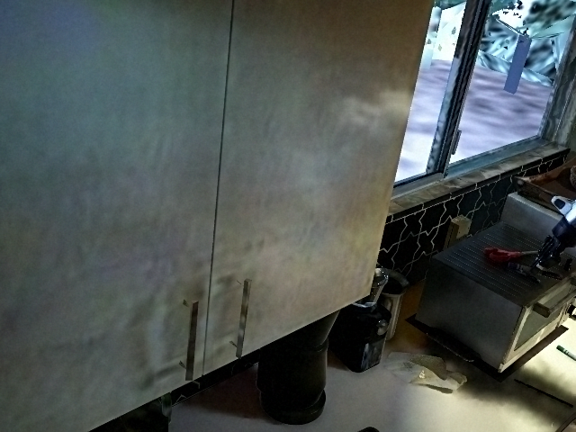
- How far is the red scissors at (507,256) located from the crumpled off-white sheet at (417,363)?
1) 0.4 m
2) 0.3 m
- 1
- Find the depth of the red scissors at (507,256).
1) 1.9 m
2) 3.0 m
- 1
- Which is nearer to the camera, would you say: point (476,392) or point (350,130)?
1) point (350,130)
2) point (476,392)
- 1
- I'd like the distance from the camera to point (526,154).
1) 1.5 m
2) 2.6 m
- 2
